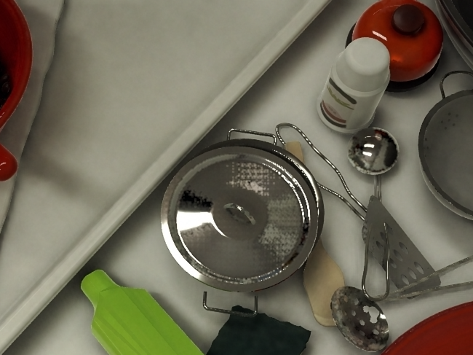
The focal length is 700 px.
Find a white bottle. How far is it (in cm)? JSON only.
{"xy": [340, 114], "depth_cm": 48.9}
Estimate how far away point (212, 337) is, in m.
0.451
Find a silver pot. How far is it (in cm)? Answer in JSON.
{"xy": [299, 164], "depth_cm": 45.7}
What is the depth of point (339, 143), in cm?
50.7
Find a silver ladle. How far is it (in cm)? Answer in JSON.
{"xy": [378, 149], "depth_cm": 48.2}
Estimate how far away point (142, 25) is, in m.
0.536
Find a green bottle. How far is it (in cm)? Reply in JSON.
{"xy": [117, 309], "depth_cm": 43.2}
